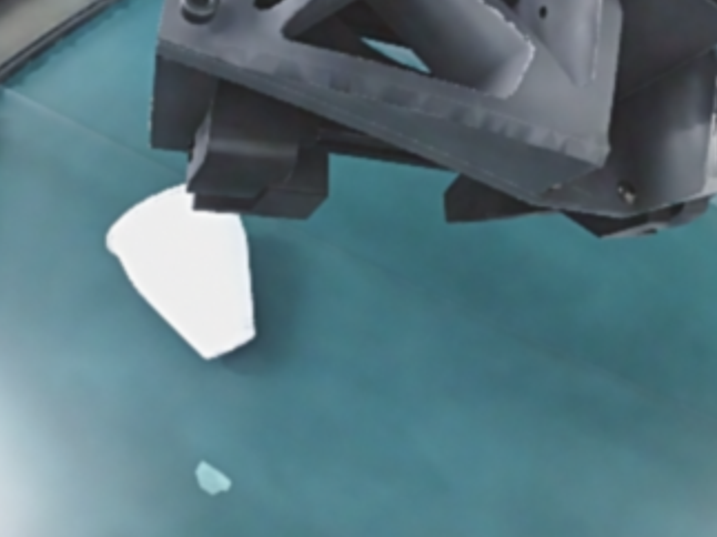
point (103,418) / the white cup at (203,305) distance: 9 centimetres
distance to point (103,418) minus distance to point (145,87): -14 centimetres
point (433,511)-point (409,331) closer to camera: point (433,511)
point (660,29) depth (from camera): 7 centimetres
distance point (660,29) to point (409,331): 26 centimetres
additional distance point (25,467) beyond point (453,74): 15 centimetres
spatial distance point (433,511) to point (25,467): 22 centimetres
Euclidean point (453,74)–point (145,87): 39 centimetres
